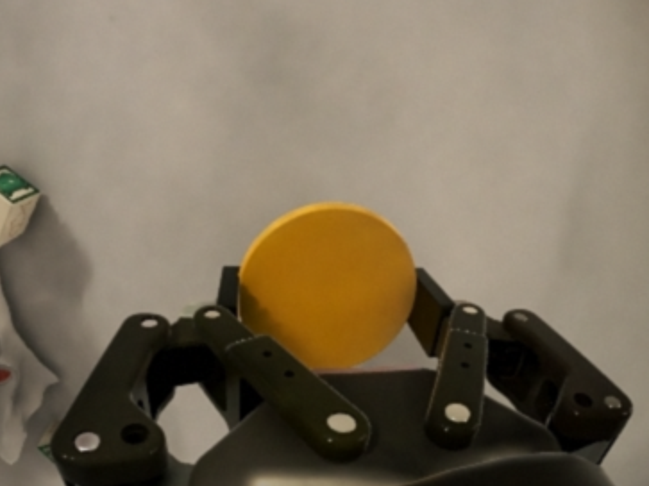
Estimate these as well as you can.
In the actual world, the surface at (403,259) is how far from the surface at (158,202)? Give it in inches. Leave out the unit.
5.0
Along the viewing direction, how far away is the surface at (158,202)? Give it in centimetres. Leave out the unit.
19.4
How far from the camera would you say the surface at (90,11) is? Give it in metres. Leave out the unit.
0.155
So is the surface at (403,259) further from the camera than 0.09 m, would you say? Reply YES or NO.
YES
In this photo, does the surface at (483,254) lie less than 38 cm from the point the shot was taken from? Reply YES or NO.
YES
